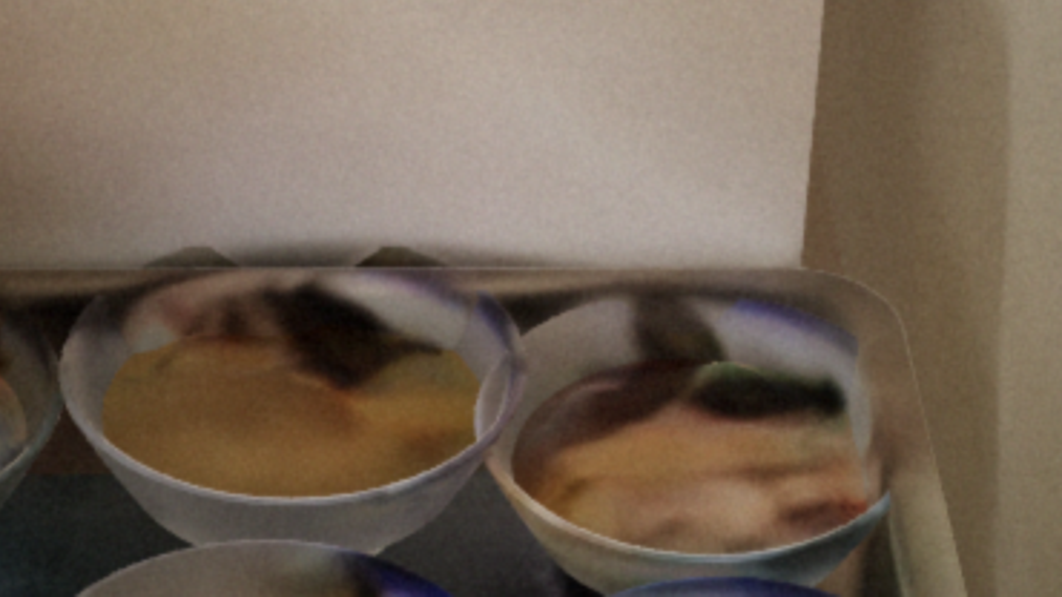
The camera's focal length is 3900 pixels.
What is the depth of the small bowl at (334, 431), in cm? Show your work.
Real size ≈ 11.9 cm
Edge pixels: (80, 428), (510, 422)
Apparent size = √((510 - 80)² + (428 - 422)²) = 430 px
Depth = focal length · real size / apparent size = 3900 · 11.9 / 430 = 107.9 cm
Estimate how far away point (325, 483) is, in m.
1.08
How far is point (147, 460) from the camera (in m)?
1.09
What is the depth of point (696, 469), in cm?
109.2
